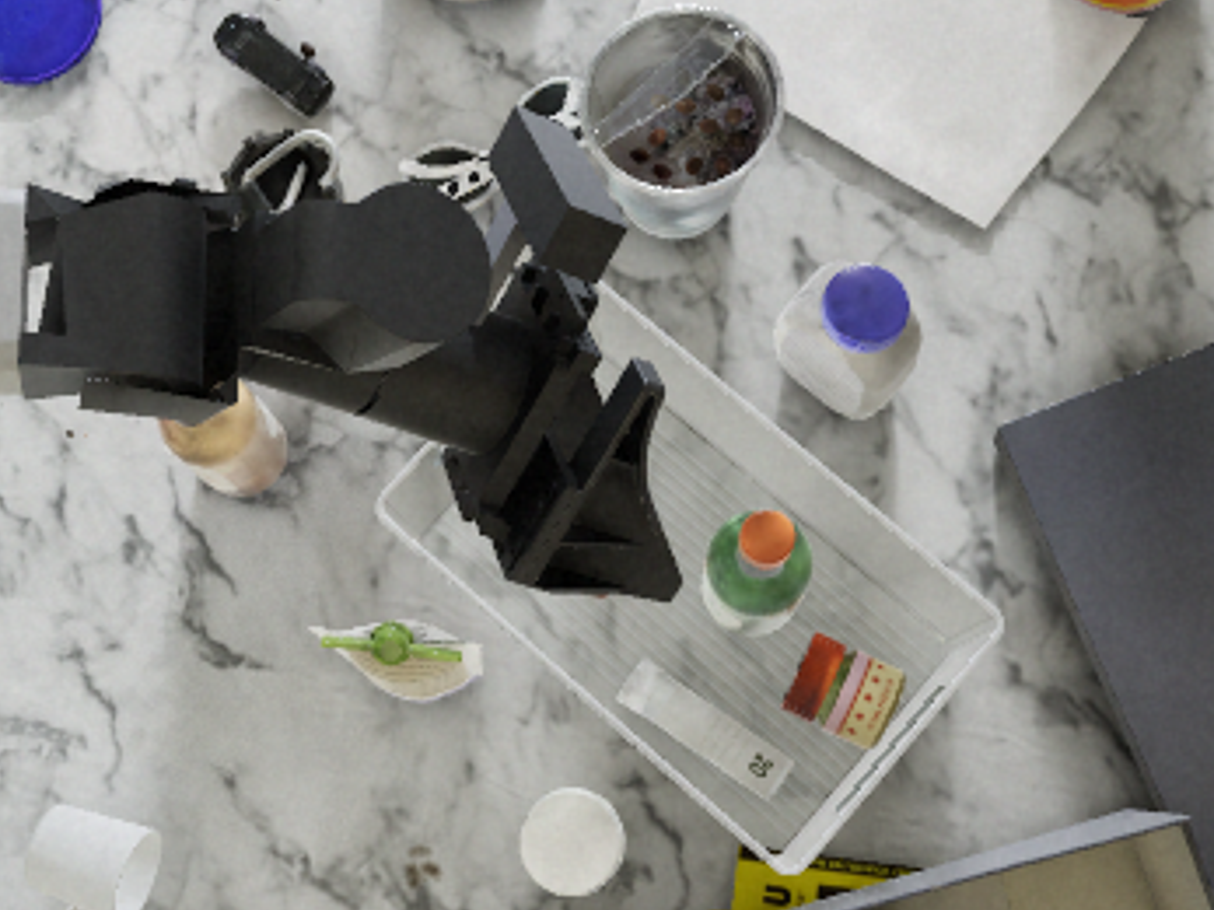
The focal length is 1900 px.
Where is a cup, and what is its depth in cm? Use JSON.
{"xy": [662, 43], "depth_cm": 91.5}
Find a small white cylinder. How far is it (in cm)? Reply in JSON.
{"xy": [117, 873], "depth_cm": 92.7}
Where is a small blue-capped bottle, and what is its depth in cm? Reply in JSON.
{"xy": [855, 393], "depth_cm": 92.5}
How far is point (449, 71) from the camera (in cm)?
104.8
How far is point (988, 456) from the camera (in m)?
0.987
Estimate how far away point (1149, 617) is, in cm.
93.3
